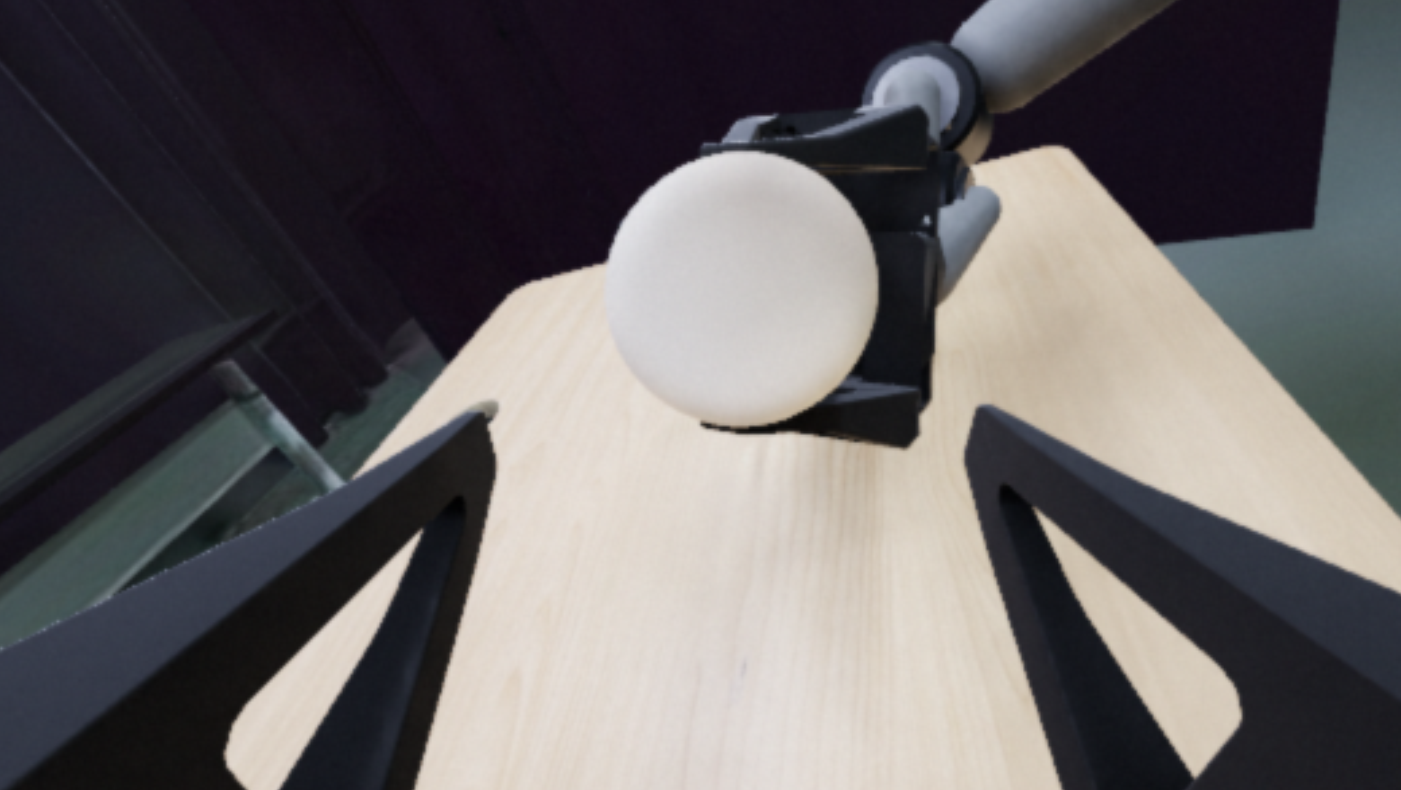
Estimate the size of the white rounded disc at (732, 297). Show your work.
Physical span ≈ 6.3 cm
Edges: (644, 386), (838, 191)
Span in the image = √((838 − 644)² + (386 − 191)²) = 275 px
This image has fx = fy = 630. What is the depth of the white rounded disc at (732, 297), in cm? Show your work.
Distance = focal length × physical span / span in the image = 630 × 6.3 / 275 = 14.4 cm
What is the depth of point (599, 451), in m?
0.417
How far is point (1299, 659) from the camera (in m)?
0.055
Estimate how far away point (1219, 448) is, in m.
0.271
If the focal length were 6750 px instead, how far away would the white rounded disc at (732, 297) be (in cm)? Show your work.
Distance = focal length × physical span / span in the image = 6750 × 6.3 / 275 = 154.6 cm
